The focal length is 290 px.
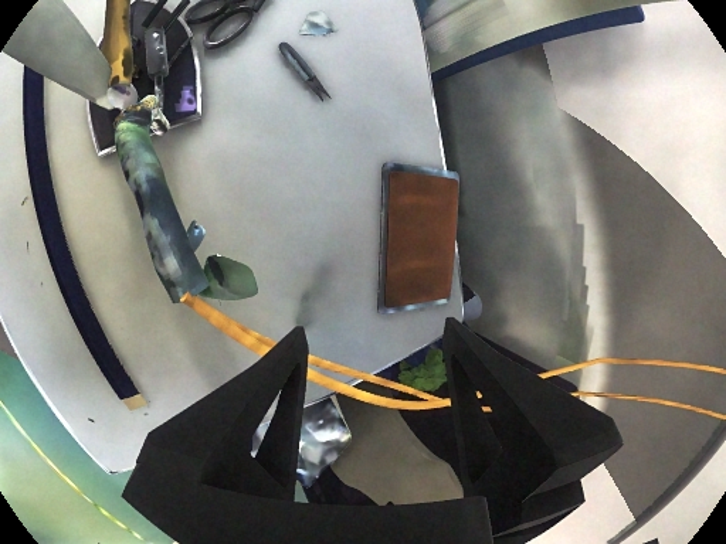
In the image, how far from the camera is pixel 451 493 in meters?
0.462

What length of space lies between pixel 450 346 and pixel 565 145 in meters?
0.841

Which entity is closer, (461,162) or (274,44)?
(274,44)

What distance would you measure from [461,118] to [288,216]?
0.878 m

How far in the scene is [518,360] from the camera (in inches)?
35.56

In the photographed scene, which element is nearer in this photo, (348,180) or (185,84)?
(185,84)

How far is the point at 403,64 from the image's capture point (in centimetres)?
38.9

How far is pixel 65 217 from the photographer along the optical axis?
234 millimetres

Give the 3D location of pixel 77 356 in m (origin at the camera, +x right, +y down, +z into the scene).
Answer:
(-0.417, 0.123, 0.268)

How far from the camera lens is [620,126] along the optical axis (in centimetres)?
45.5

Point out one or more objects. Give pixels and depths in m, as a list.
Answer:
- small thread snips (306,68): 0.324 m
- dark scissors (231,37): 0.266 m
- orange-yellow cord (341,386): 0.202 m

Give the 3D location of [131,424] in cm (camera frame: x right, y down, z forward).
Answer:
(-37.4, 24.6, 32.0)

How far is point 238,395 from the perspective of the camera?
0.065 metres

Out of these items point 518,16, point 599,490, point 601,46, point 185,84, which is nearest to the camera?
point 185,84

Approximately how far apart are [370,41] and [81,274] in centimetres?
53.7

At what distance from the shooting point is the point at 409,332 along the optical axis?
510 mm

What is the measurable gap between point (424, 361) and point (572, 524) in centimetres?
147.8

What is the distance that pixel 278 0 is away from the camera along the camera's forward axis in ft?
0.923
